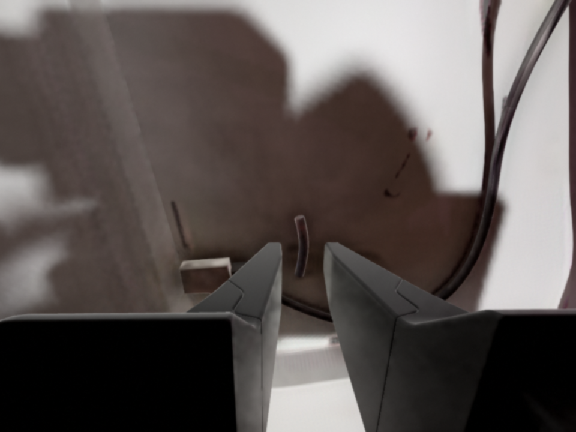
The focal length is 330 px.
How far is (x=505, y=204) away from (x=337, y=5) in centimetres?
8.7

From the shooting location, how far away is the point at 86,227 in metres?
0.095

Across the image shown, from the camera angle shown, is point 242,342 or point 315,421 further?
point 315,421

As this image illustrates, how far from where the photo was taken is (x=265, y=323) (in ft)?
0.212

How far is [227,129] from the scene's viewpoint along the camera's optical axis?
0.104 meters

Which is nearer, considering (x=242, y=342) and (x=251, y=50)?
(x=242, y=342)

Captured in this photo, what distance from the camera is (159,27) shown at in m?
0.093

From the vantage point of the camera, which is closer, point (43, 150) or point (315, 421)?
point (43, 150)

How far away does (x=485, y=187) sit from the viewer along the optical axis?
4.54 inches

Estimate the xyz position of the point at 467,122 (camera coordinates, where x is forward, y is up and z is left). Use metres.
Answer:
(0.107, 0.030, -0.057)

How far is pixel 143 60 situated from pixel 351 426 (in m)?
0.151

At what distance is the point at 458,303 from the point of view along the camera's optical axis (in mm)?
133

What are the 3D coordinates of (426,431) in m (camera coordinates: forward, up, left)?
(0.052, -0.034, -0.021)

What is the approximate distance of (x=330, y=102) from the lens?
0.103 metres

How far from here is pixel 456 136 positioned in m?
0.108

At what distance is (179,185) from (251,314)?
0.211ft

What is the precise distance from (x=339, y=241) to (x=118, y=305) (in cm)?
7.6
